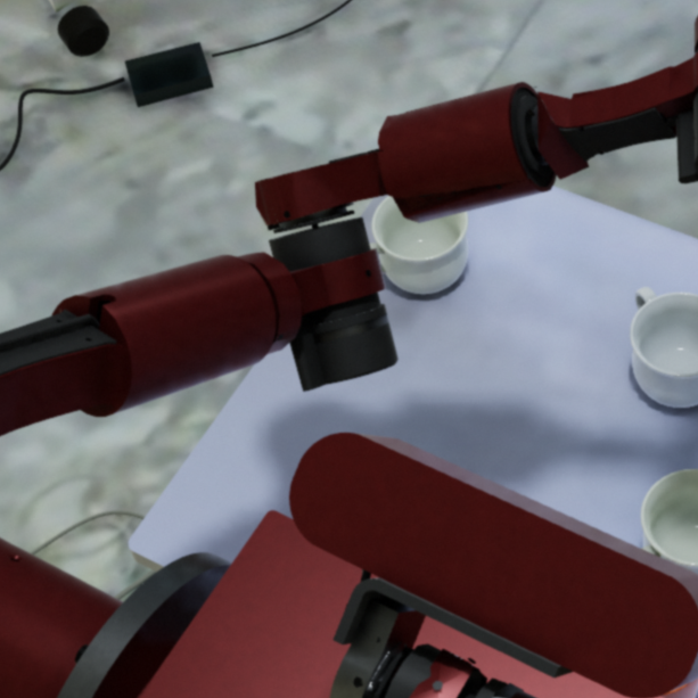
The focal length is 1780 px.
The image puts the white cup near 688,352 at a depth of 1.51m.
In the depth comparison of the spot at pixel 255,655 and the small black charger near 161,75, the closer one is the spot at pixel 255,655.
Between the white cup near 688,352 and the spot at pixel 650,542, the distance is 0.23m.
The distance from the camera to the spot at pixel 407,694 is 0.62m.
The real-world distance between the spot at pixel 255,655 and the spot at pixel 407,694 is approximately 0.18m.
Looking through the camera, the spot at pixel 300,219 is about 1.18m away.
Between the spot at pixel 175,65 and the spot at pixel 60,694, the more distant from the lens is the spot at pixel 175,65.
